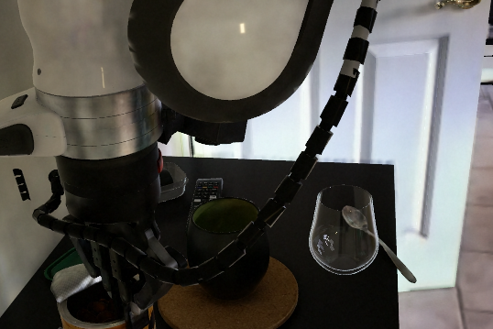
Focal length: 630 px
Set the gripper width for the clear stemless glass: how wide is it?
[A] 4.0 centimetres
[B] 8.4 centimetres
-> B
Estimate the true distance between the silver spoon located at <394, 257> and the clear stemless glass located at <345, 209>.
[A] 9.4 centimetres
[B] 20.4 centimetres
-> A
What would a ruler say the clear stemless glass is, lengthwise?
[A] 7.0 centimetres
[B] 11.9 centimetres
-> B
